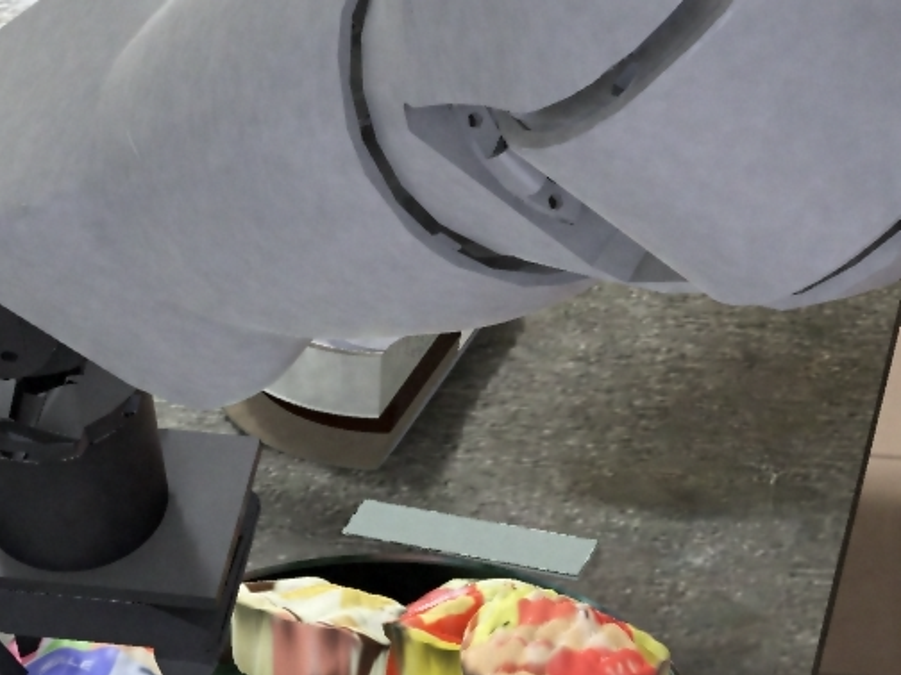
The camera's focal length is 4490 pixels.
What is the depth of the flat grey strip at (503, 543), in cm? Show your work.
Real size ~ 9.6 cm
Endpoints: (353, 514), (588, 560)
Size in the image = sqrt((588 - 353)**2 + (560 - 514)**2) = 239 px
Depth = focal length * real size / size in the image = 4490 * 9.6 / 239 = 180.4 cm
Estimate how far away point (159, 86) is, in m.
1.054
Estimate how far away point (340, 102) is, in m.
0.973
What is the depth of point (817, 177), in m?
0.844
